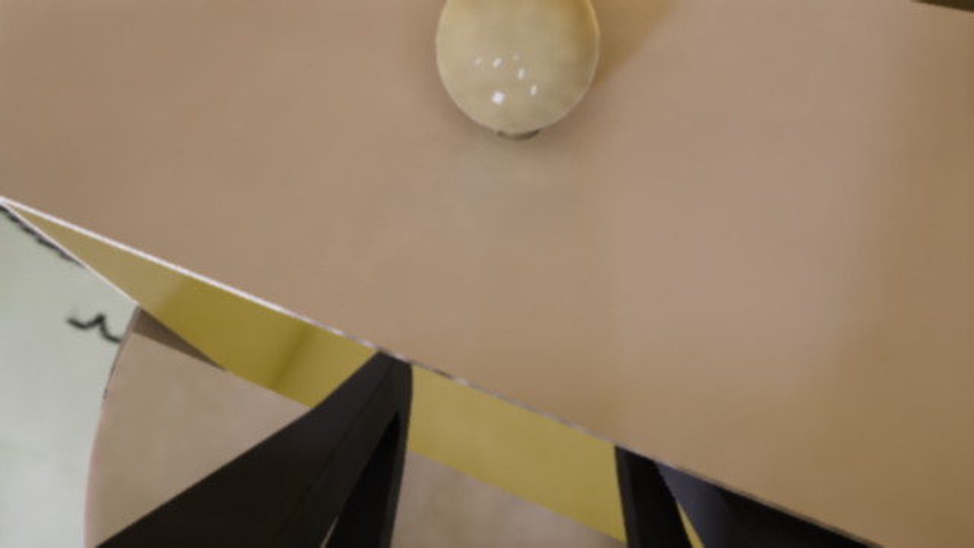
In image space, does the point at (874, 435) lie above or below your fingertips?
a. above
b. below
b.
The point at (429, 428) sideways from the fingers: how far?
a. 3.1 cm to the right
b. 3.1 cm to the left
b.
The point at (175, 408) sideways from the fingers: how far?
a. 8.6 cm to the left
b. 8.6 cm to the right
a.
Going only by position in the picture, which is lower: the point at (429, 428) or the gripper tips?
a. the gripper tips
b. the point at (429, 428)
b.
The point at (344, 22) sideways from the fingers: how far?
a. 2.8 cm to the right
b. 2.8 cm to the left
b.
